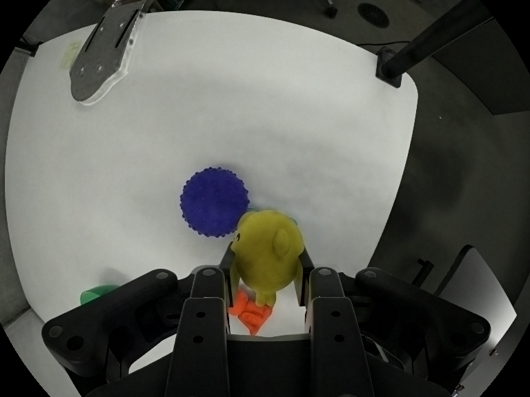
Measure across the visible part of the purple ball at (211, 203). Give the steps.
Actual span ≈ 8.1 cm
Edges: (196, 231), (231, 170)
Span in pixels = √((231 - 196)² + (231 - 170)²) = 70 px
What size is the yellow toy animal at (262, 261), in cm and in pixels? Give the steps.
Actual span ≈ 4.3 cm
Edges: (255, 290), (277, 211)
Span in pixels = √((277 - 255)² + (290 - 211)²) = 82 px
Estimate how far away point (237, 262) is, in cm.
9.7
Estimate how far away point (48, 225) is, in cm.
30.8
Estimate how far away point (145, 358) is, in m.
0.361
